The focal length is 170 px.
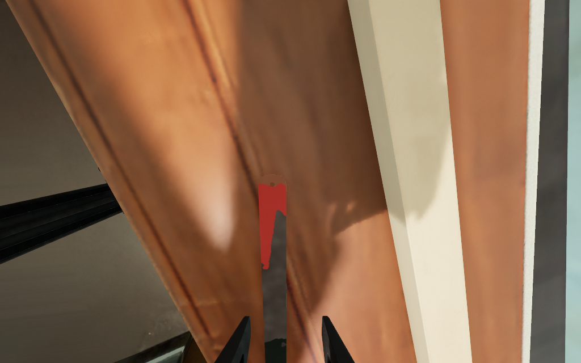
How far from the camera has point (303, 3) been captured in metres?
0.102

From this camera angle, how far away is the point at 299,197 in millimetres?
131

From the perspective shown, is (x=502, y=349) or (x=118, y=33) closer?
(x=118, y=33)

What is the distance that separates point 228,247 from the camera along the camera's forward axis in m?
0.142

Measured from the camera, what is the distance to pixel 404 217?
111 mm

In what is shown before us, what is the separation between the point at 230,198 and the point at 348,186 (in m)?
0.092

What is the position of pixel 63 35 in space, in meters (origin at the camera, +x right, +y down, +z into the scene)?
(-0.144, -0.093, 0.107)

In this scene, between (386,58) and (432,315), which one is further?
(432,315)

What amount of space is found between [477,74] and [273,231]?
0.178m

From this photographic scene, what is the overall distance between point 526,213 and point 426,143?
123 millimetres

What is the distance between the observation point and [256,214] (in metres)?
0.134

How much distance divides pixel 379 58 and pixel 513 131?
0.118m

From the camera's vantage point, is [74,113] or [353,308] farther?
[353,308]

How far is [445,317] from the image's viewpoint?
12.8 cm

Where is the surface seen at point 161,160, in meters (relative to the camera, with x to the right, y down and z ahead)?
(-0.095, -0.016, 0.125)

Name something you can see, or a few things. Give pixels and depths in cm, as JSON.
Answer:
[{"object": "long cream strip", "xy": [413, 204], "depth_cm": 10.8}]

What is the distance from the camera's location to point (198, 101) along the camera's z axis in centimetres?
11.5

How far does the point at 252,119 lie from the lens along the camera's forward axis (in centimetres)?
11.8
